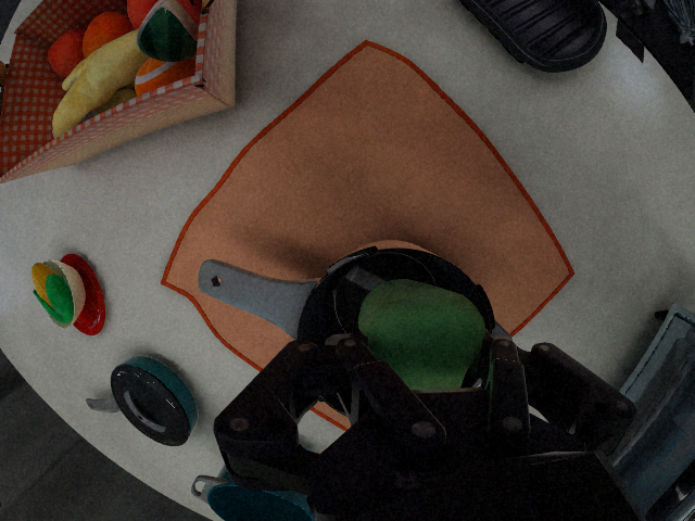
### Is it more than 0.2 m from the camera to the teal frying pan seen at (189, 401)? Answer yes or no.
Yes

### What is the direct line distance between the toy corn cob seen at (57, 305) and the teal frying pan seen at (189, 401)? Use m.
0.179 m

### Depth of the toy corn cob seen at (57, 305) from the viewer? Use m.
0.213 m

### What's the depth of the surface at (456, 246) in this frame? Use m.
0.234 m

### What is the distance between the surface at (593, 86) and the surface at (270, 426), measured point to point? Use m.
0.359 m

### What depth would a depth sensor at the camera report for the surface at (270, 426)? Use m.
0.075 m

### Quick one: the surface at (538, 305) nearer the lens than the surface at (108, 364)? Answer yes or no.
Yes

